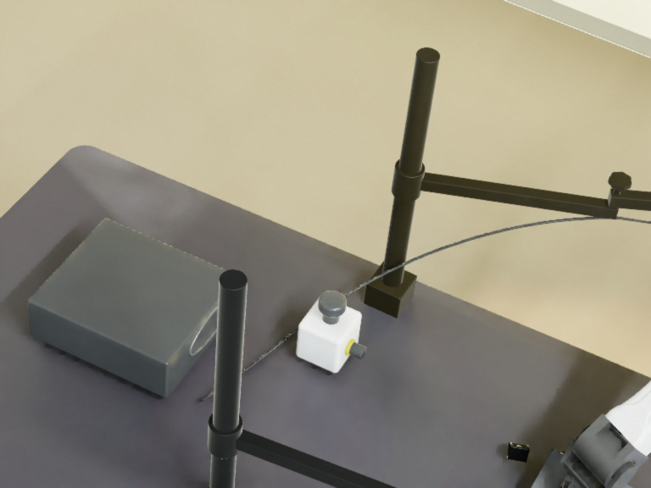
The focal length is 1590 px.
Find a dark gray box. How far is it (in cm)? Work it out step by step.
Position in the image: (145, 341)
Endpoints: (56, 269), (211, 341)
Span in the image = √((211 - 56)² + (341 - 269)²) = 171 px
Actual span ≈ 25.5 cm
Depth = focal length · actual span / span in the image = 1590 · 25.5 / 171 = 237.1 cm
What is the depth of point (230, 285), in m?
1.83
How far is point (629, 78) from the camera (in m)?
4.09
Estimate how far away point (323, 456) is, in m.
2.27
